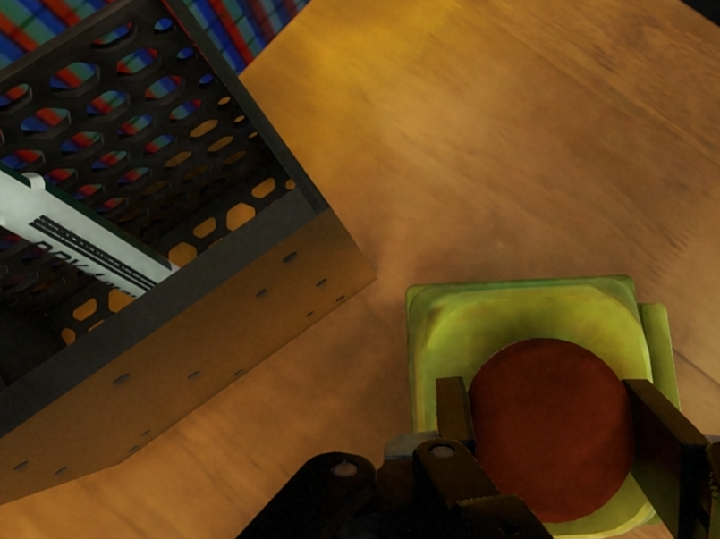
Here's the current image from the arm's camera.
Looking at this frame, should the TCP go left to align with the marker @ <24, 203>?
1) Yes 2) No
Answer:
1) Yes
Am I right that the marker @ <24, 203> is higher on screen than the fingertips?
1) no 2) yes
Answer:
2) yes
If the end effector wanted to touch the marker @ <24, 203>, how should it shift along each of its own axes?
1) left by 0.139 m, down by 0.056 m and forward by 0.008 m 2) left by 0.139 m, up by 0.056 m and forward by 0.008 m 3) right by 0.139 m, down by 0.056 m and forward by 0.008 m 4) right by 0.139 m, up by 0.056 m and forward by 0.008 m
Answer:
2) left by 0.139 m, up by 0.056 m and forward by 0.008 m
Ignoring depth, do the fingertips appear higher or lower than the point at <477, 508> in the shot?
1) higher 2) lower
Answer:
1) higher
